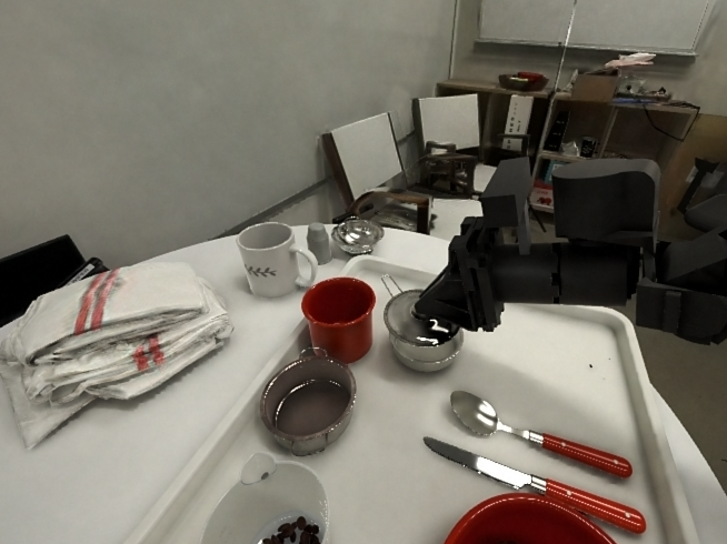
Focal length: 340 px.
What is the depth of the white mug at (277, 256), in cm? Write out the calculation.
Actual span ~ 12.1 cm
Edge pixels: (267, 222), (289, 292)
Apparent span = sqrt((289 - 267)**2 + (292 - 222)**2) = 73 px
Distance = focal length * actual span / apparent span = 340 * 12.1 / 73 = 56.4 cm
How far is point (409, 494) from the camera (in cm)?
32.0
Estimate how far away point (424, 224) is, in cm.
121.6
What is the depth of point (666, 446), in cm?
34.4
